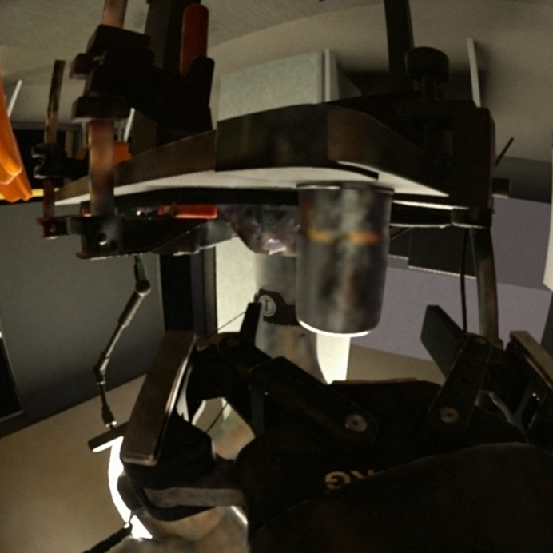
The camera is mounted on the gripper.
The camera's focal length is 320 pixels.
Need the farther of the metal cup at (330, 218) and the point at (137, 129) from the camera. the point at (137, 129)
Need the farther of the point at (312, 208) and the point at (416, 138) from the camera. the point at (416, 138)
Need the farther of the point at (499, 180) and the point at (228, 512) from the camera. the point at (228, 512)
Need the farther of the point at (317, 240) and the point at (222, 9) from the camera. the point at (222, 9)
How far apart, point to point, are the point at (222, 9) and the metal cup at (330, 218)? about 149.0 cm
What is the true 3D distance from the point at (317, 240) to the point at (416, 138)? about 30.1 cm
